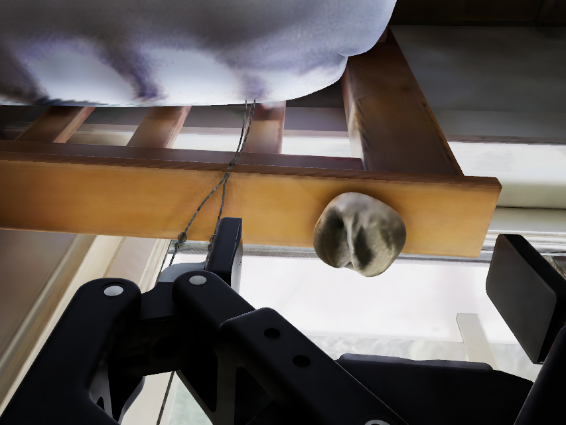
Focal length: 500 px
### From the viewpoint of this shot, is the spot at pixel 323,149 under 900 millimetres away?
Yes

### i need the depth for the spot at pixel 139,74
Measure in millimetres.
430

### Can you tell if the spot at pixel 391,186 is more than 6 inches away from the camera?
Yes

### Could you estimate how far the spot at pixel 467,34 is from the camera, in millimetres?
1080

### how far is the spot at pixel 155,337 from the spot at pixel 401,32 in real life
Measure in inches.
43.5

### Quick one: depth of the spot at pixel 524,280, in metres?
0.141

